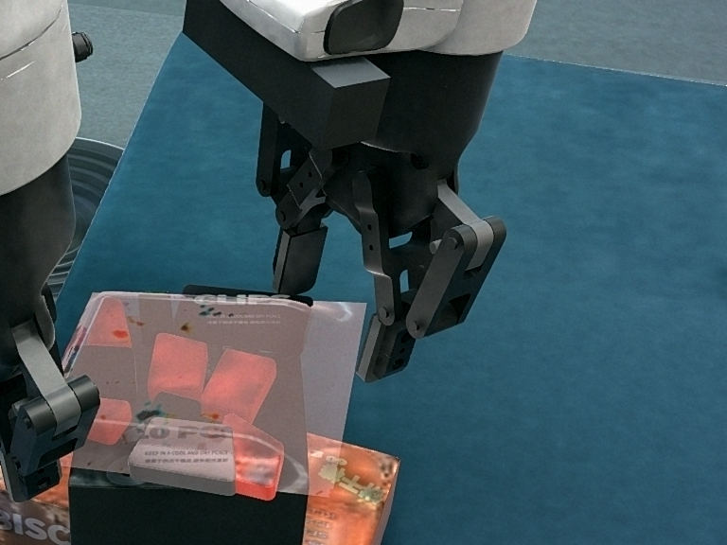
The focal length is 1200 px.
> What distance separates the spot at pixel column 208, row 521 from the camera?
52.0 centimeters
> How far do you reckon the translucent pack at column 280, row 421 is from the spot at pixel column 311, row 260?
9.8 centimeters
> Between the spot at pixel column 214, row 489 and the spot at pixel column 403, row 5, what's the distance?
21.2 centimeters
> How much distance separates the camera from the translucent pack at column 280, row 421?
51.0 centimeters
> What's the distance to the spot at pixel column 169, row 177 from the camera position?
85.6 centimeters
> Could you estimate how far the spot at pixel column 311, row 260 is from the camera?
57.9 centimeters
